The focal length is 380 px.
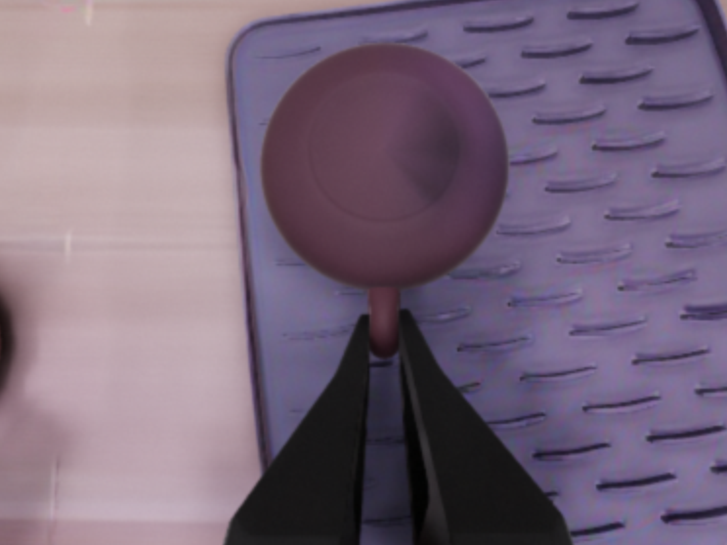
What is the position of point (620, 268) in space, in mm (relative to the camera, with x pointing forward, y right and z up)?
(165, 116, 3)

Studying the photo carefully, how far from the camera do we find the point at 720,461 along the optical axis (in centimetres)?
16.3

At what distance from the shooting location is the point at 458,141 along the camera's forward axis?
0.10 m

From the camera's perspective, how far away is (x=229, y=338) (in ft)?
0.58

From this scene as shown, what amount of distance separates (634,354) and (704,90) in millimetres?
127

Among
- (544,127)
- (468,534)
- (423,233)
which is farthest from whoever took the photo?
(544,127)

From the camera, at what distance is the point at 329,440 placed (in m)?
0.08

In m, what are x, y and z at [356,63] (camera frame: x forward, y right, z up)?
(0.106, -0.001, 0.062)

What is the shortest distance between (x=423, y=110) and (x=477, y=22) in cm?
10.4

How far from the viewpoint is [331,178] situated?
0.344 ft

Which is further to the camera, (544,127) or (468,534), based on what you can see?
(544,127)

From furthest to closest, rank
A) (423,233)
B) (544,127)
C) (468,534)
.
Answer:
1. (544,127)
2. (423,233)
3. (468,534)

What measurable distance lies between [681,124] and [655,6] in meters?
0.06

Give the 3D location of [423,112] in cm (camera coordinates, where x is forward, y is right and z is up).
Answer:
(10.4, 1.8, 4.6)

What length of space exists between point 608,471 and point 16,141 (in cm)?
30.6

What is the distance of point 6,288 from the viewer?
18.1 cm

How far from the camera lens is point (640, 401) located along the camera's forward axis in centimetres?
16.2

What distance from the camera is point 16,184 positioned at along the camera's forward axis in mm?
181

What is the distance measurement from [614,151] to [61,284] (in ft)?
0.85

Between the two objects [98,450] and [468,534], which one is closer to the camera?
[468,534]

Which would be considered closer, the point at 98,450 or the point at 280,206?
the point at 280,206

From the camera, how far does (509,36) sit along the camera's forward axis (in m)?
0.17

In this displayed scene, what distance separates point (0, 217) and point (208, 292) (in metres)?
0.10
